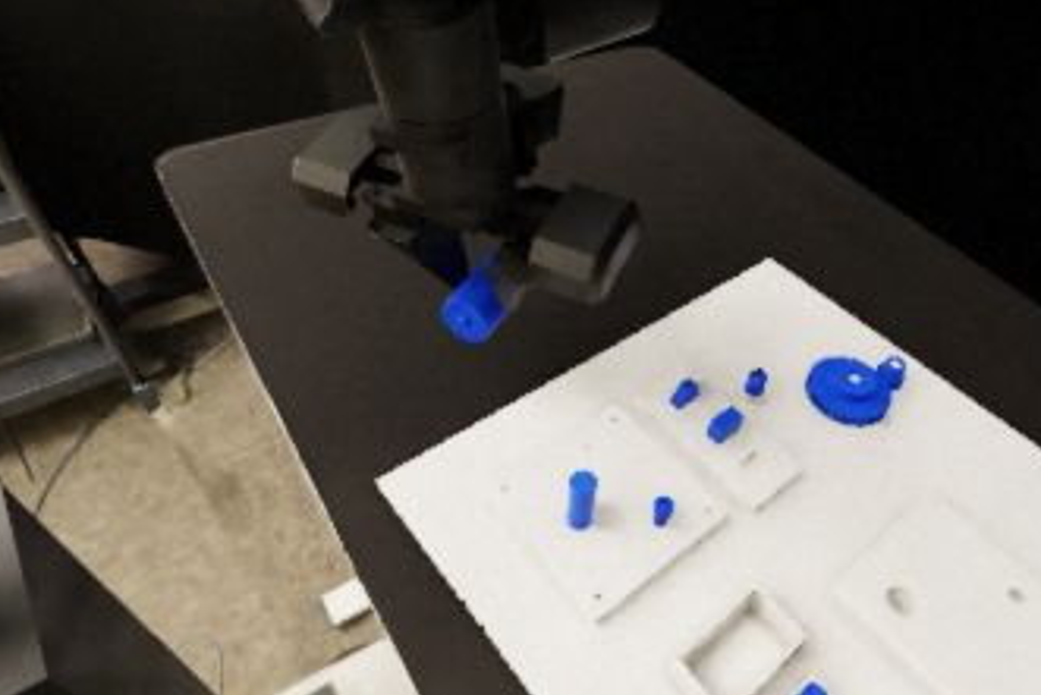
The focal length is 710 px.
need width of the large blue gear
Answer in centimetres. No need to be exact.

6 cm

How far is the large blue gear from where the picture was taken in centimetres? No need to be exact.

51 cm

